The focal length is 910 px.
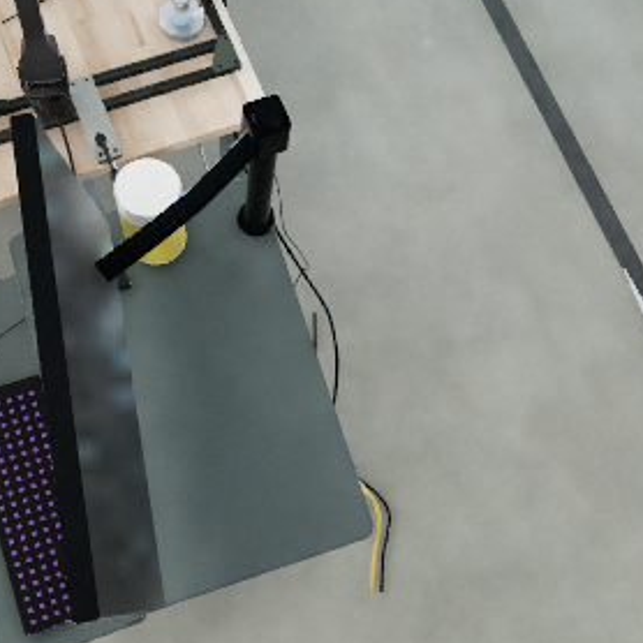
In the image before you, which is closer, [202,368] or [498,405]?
[202,368]

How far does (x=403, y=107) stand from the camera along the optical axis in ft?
9.196

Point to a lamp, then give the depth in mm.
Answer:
(181, 21), 1907 mm

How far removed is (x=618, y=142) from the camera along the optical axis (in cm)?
285.2

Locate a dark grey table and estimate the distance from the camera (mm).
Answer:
[195, 449], 1547 mm

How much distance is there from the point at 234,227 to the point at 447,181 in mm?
1225

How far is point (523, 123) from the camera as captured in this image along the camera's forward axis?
9.296ft

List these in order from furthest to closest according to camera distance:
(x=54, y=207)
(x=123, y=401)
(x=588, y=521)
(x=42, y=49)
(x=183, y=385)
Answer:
(x=588, y=521) > (x=42, y=49) > (x=183, y=385) > (x=123, y=401) > (x=54, y=207)

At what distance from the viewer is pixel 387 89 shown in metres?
2.816

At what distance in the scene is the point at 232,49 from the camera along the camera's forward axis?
191.0 centimetres

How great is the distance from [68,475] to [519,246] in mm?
1965

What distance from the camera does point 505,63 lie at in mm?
2890

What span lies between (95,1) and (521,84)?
1.454 meters

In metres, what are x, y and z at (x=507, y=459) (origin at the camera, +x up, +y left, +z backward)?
(-0.383, -0.519, -2.512)

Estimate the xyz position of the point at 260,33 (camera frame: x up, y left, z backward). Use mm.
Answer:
(887, 188, -2823)

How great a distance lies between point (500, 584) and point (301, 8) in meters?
1.827

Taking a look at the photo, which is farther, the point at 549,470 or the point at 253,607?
the point at 549,470

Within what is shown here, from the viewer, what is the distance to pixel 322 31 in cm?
285.0

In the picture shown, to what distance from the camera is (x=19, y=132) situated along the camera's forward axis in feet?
3.613
